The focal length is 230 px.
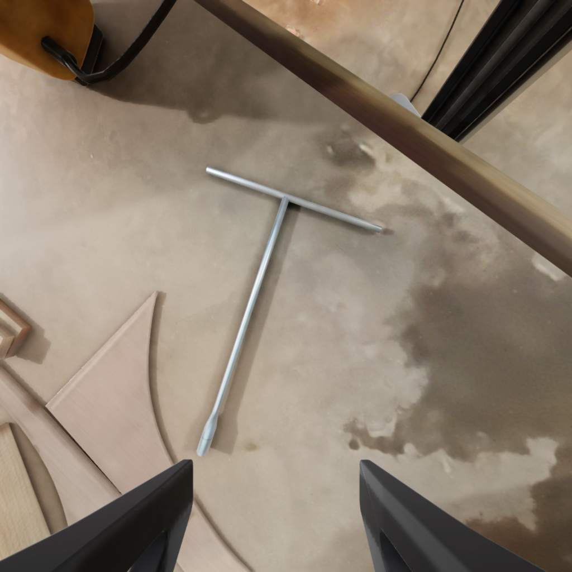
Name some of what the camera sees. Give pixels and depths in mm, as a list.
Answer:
- brown curved wooden offcut (123, 410): 279 mm

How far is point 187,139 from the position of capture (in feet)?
0.836

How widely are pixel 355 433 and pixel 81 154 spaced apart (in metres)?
0.445

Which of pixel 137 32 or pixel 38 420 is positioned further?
pixel 38 420

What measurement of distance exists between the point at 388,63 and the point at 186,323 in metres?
1.261

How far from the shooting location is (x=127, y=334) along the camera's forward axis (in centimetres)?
27.2

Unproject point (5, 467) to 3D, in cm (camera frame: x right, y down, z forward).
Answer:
(-35.2, 22.8, 29.1)

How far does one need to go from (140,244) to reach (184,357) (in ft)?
0.463

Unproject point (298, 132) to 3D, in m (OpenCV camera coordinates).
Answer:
(0.012, -0.158, 0.239)

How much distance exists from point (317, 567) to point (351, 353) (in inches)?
9.96

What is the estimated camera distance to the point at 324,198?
0.240 meters

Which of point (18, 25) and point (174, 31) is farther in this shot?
point (174, 31)

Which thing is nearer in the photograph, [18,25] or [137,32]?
[18,25]

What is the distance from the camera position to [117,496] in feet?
0.938

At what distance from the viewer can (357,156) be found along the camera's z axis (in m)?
0.233

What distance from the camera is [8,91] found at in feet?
0.917

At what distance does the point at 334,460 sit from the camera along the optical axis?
10.04 inches

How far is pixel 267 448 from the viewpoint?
0.867ft
